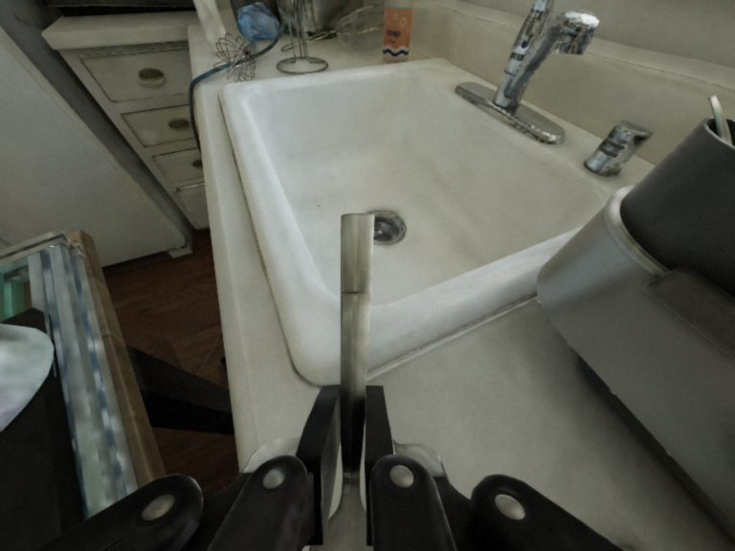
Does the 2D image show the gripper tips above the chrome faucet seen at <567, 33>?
no
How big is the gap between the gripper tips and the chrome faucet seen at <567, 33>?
33.4cm
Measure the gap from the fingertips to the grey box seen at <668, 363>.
13.9cm
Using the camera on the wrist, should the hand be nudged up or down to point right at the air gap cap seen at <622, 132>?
up
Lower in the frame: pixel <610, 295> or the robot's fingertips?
the robot's fingertips
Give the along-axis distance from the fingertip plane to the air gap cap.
21.8cm
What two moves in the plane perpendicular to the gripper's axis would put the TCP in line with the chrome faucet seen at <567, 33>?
17.6cm to the right, then 25.5cm up
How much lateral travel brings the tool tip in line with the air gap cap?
32.3cm to the right
